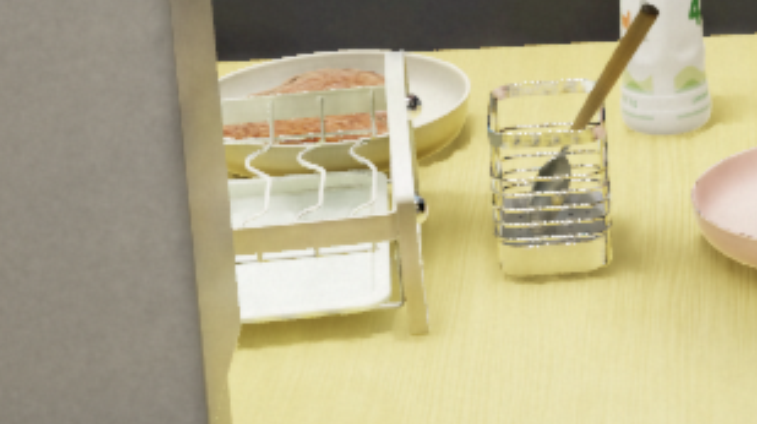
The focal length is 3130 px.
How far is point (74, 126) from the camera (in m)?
1.506
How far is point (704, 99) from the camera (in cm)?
230.7
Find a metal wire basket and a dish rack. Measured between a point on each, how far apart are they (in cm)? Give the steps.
Metal wire basket: pixel (581, 226), depth ≈ 210.0 cm
Dish rack: pixel (331, 229), depth ≈ 194.5 cm
Difference across the image ≈ 15.1 cm
Depth difference = 210.0 - 194.5 = 15.5 cm
Total distance = √(difference across the image² + depth difference²) = √(15.1² + 15.5²) = 21.6 cm
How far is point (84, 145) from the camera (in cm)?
150.9
